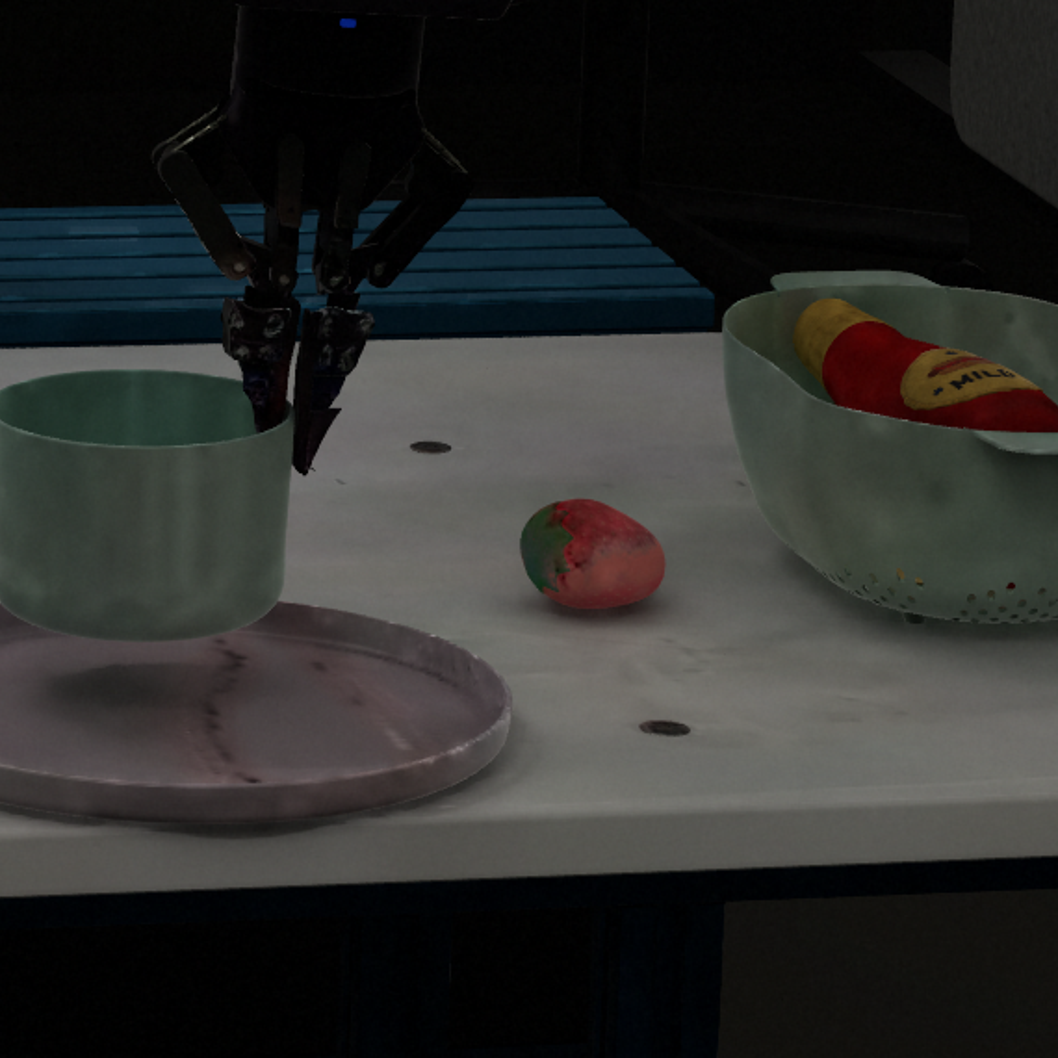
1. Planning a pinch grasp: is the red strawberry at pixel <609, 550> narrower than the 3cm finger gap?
No.
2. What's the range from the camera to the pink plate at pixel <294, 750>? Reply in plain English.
Depth: 294cm.
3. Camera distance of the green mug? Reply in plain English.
I'd say 293cm.
